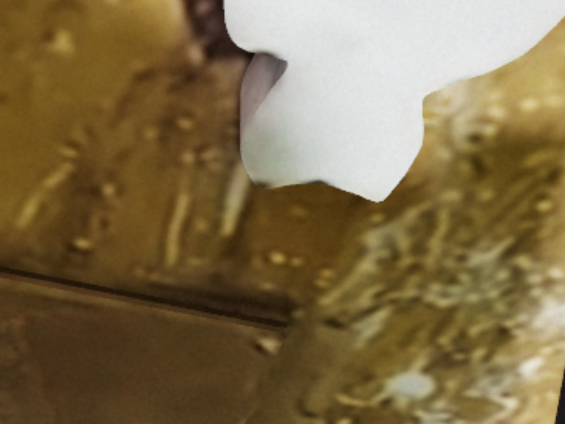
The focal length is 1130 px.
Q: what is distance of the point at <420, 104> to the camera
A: 6.3 inches
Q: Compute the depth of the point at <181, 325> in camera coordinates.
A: 8.6 inches
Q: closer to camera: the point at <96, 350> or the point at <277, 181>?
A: The point at <277, 181>
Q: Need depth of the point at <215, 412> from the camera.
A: 9.4 inches
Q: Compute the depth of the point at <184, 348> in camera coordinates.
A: 8.8 inches
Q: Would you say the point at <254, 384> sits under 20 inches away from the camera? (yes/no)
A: Yes
